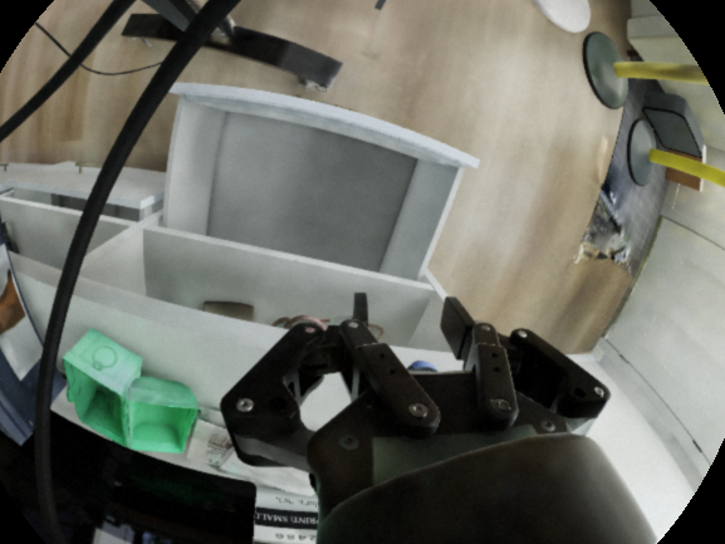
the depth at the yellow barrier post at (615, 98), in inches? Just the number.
25.9
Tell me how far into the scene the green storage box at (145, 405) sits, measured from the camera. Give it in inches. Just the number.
9.2
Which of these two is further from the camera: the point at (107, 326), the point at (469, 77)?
point at (469, 77)
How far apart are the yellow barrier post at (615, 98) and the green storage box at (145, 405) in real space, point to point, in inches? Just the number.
64.1
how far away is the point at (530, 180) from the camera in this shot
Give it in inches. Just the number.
32.5
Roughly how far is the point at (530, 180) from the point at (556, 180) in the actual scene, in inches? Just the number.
5.3
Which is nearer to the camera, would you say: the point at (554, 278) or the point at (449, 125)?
point at (449, 125)
